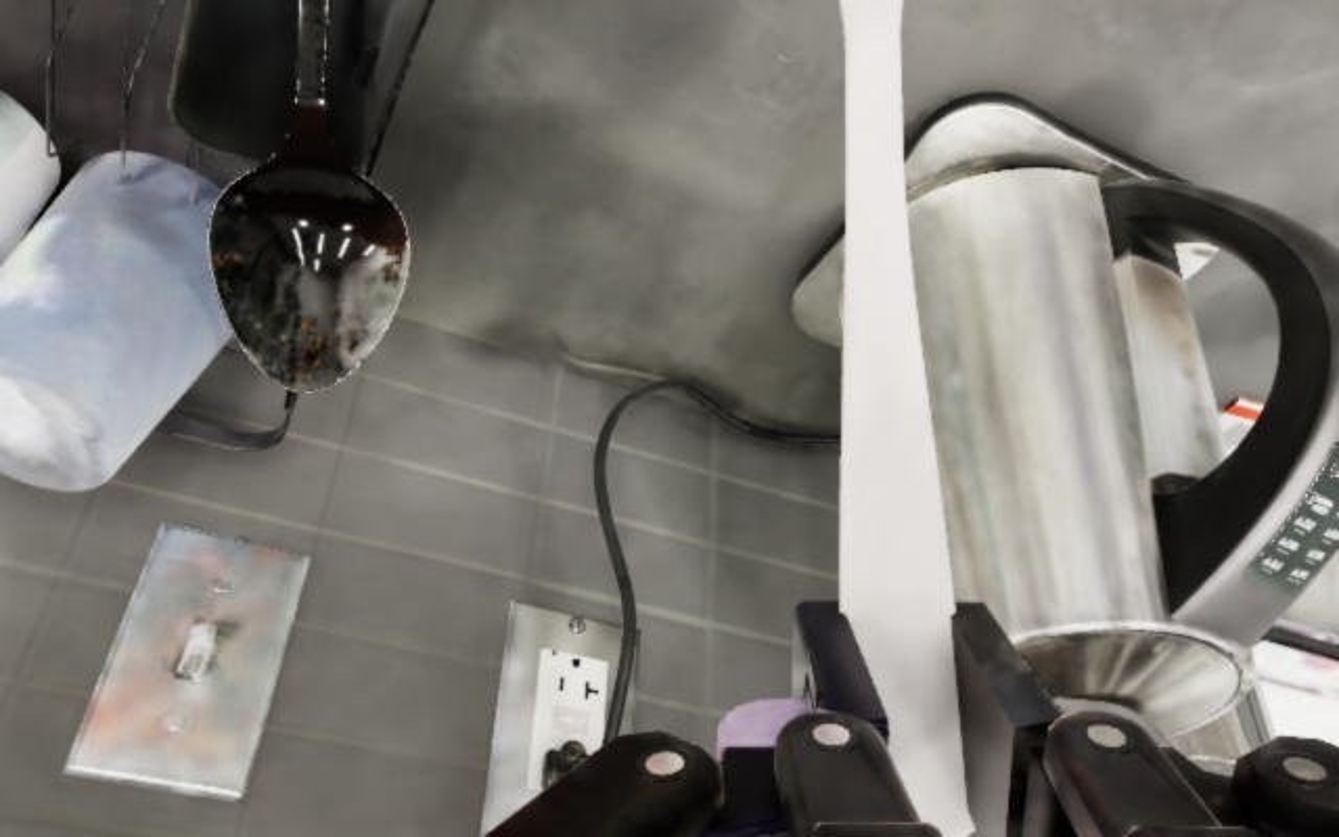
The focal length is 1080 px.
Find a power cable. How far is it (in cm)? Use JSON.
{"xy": [601, 482], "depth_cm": 50.1}
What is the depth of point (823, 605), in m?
0.16
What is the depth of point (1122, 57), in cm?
45.6
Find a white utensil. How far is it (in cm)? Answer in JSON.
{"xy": [888, 519], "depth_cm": 15.9}
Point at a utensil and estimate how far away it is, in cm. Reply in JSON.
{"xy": [283, 273], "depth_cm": 33.2}
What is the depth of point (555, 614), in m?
0.53
